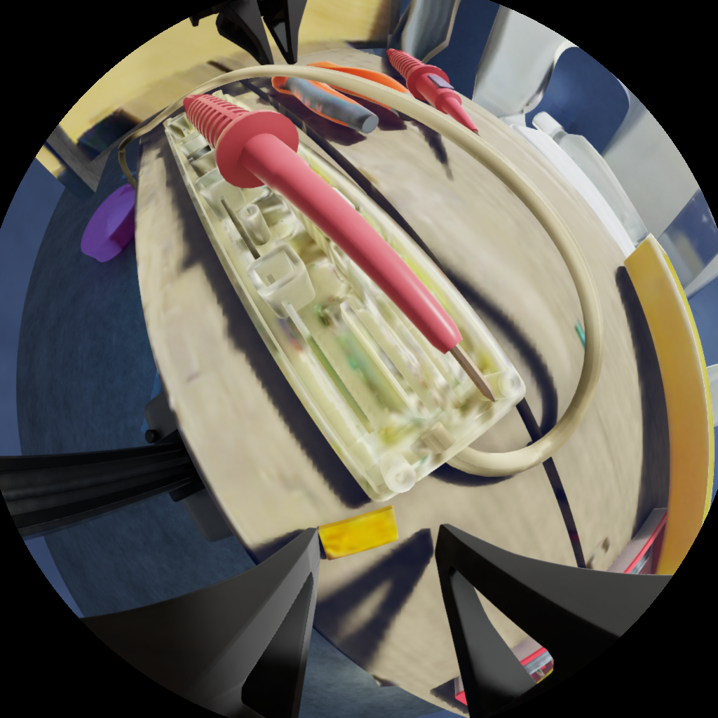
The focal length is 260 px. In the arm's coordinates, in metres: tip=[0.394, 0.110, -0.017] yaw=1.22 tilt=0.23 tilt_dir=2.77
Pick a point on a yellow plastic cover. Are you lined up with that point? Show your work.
Yellow plastic cover: pixel (641, 265)
Going straight down, the gripper lands at: (378, 537)
Gap right in the image ≈ 0.152 m
Gap up in the image ≈ 0.110 m
Image right, in the arm's axes = (cos(yaw), sin(yaw)) = (cos(1.22), sin(1.22)) = (0.344, 0.939)
Image up, in the arm's axes = (-sin(yaw), cos(yaw)) = (-0.939, 0.344)
Move = gap right * image right + gap up * image up = 0.152 * (0.344, 0.939) + 0.110 * (-0.939, 0.344) = (-0.051, 0.181) m
Goal = tip + move = (0.394, 0.110) + (-0.051, 0.181) = (0.343, 0.291) m
Length of the move = sqrt((-0.051)^2 + 0.181^2) = 0.188 m
Lined up (within 0.02 m)? 0.188 >= 0.02, so no
